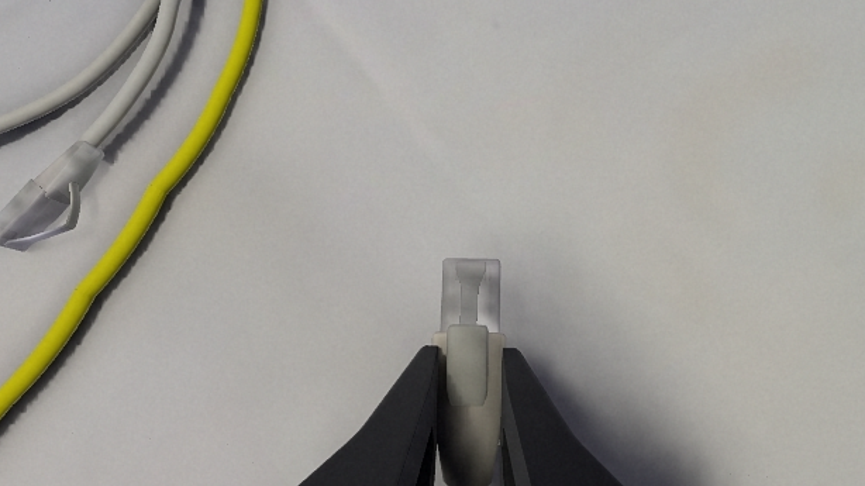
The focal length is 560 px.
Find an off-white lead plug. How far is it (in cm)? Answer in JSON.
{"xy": [469, 465], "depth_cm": 10.3}
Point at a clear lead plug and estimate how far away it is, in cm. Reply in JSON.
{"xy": [10, 224], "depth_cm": 16.5}
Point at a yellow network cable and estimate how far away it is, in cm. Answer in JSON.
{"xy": [31, 375], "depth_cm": 16.2}
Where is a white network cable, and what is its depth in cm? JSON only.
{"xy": [93, 131], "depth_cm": 17.3}
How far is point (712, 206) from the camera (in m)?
0.17
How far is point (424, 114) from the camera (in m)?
0.18
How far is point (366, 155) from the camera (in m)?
0.18
